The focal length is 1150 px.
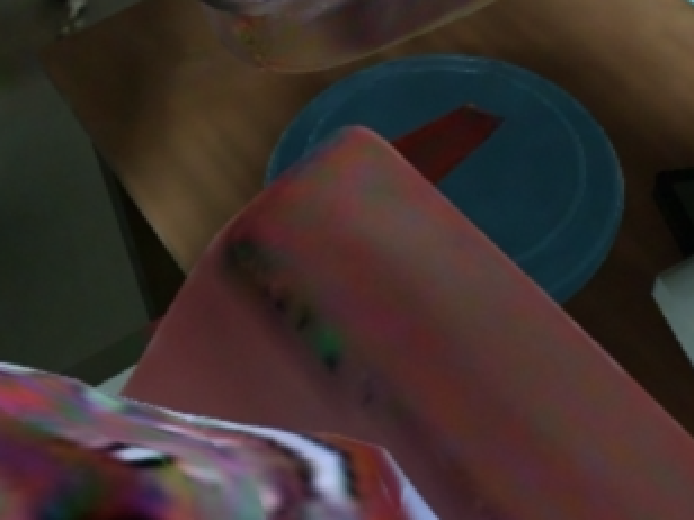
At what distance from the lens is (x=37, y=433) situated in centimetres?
13.5

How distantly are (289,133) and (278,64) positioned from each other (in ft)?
0.46

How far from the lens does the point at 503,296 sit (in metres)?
0.26

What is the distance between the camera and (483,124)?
419mm

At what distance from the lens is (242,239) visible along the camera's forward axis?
27.0 centimetres

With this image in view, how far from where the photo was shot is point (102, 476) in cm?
12.9

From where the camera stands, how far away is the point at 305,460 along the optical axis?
0.468ft

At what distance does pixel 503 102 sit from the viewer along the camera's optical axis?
0.64 m

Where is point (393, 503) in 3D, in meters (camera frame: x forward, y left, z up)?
(0.144, -0.006, -0.031)

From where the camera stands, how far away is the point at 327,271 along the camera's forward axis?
26.1 cm

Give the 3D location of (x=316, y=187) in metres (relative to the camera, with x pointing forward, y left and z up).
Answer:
(0.276, 0.007, 0.017)

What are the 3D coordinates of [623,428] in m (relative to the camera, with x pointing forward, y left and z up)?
(0.237, -0.057, -0.035)

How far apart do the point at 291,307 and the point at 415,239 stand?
0.03 meters

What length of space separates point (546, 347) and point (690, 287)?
87mm

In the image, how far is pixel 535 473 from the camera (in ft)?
0.76
